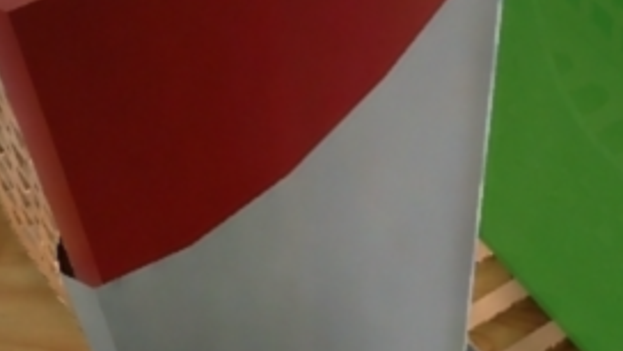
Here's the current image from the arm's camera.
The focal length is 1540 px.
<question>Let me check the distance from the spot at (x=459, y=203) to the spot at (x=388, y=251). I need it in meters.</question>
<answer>approx. 0.006 m</answer>
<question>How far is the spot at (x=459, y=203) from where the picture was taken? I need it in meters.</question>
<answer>approx. 0.063 m</answer>
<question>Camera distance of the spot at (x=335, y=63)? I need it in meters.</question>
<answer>approx. 0.045 m</answer>
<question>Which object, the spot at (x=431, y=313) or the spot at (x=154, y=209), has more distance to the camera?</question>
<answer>the spot at (x=431, y=313)</answer>
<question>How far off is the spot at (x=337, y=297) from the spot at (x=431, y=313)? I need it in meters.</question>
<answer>approx. 0.014 m</answer>
